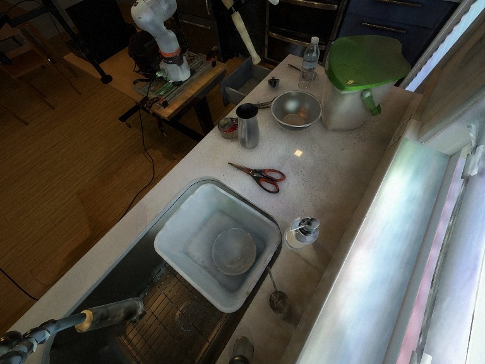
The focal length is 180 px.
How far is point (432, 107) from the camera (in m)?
0.547
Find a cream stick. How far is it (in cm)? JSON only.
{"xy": [247, 41], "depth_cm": 83.4}
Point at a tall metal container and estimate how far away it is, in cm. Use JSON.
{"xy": [244, 119], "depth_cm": 58.7}
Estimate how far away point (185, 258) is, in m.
0.714
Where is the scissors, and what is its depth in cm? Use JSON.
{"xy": [243, 169], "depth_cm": 67.1}
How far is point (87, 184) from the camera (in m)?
1.811
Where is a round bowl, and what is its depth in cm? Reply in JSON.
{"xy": [229, 261], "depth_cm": 73.1}
